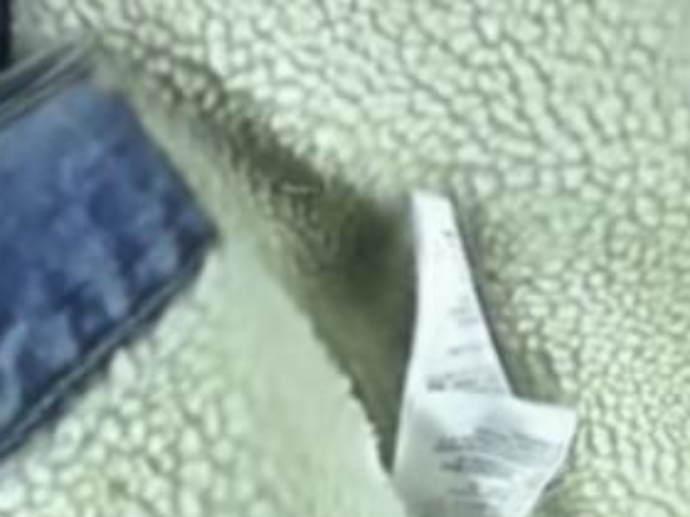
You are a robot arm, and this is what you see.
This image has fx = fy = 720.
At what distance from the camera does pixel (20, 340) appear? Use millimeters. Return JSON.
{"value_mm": 117}
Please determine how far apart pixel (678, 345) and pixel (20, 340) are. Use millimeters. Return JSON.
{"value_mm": 145}
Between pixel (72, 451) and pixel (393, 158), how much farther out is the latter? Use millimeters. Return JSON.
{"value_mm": 44}
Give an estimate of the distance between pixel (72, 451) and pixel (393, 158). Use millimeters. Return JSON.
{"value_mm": 89}
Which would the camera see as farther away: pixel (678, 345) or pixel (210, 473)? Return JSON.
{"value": "pixel (678, 345)"}
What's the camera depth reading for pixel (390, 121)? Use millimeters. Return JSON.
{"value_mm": 156}
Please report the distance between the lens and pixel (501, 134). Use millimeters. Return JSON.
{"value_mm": 155}
